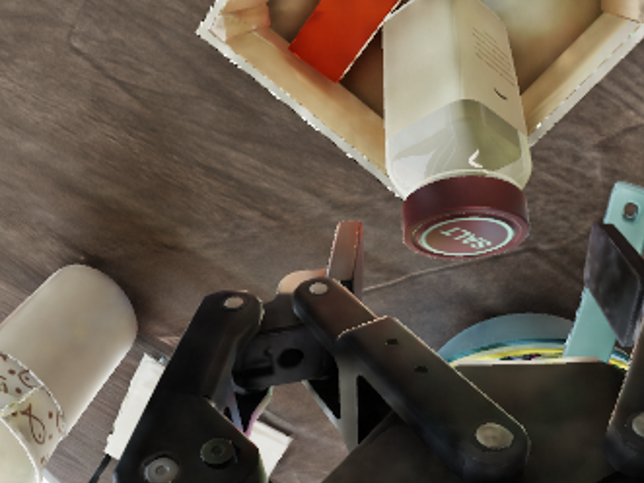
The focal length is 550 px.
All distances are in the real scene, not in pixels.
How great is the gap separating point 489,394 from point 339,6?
0.19 m

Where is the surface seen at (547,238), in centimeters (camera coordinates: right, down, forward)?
(12.2, -0.2, 27.9)

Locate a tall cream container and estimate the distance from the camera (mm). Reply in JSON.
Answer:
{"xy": [78, 308], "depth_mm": 325}

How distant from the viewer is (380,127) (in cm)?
25.4

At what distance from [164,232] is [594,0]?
27.6cm

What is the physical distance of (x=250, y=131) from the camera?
290mm

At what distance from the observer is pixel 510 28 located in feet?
0.75

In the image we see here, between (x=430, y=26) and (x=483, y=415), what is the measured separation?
6.29 inches

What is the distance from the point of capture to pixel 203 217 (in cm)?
32.3

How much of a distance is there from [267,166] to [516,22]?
0.496 feet

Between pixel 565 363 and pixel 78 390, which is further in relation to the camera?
pixel 78 390

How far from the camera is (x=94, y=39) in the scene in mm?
285

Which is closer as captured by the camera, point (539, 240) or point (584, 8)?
point (584, 8)

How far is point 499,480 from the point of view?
69 millimetres

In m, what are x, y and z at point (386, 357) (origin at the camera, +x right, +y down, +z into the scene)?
(0.011, 0.020, 0.091)

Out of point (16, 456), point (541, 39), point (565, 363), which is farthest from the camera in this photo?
point (16, 456)

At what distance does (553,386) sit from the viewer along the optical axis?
0.09 m

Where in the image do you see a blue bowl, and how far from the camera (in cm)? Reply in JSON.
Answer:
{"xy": [508, 332], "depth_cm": 25.4}

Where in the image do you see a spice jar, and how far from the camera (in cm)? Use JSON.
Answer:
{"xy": [467, 88], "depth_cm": 17.2}

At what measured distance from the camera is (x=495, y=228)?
0.17m
